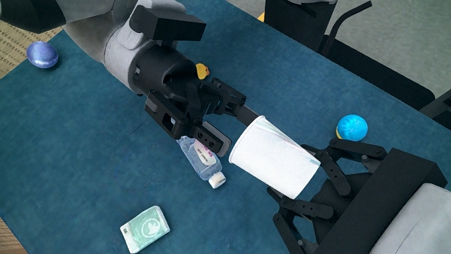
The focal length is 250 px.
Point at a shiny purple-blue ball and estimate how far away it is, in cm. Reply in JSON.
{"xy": [42, 54], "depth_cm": 58.5}
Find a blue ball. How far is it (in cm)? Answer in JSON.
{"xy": [352, 131], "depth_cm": 45.8}
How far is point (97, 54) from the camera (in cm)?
34.9
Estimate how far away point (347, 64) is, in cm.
127.1
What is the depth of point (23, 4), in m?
0.234
